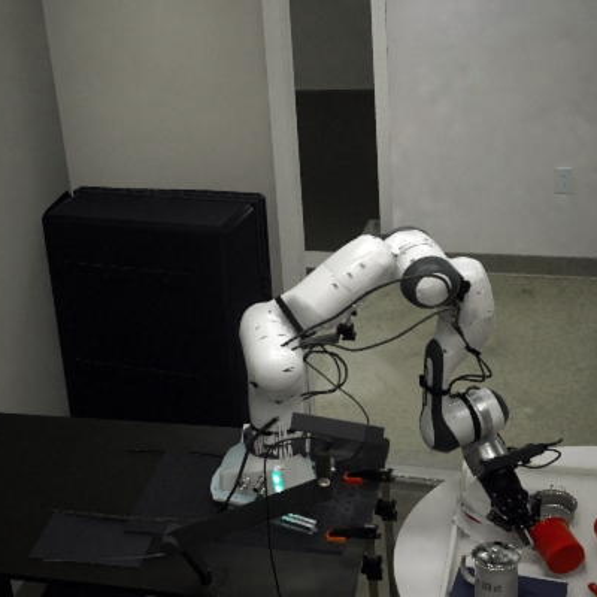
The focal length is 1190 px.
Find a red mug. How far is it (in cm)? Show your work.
Position in the image: (563, 554)
Endpoints: (540, 521), (571, 571)
Size in pixels = √((571 − 540)² + (571 − 521)²) = 59 px
Actual size ≈ 11.5 cm
Distance = focal length × actual size / size in pixels = 1190 × 11.5 / 59 = 231.9 cm
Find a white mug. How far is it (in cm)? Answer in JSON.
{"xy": [500, 584], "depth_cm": 228.1}
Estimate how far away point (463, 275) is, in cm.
228.5
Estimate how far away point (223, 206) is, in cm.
361.4
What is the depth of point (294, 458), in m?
2.412
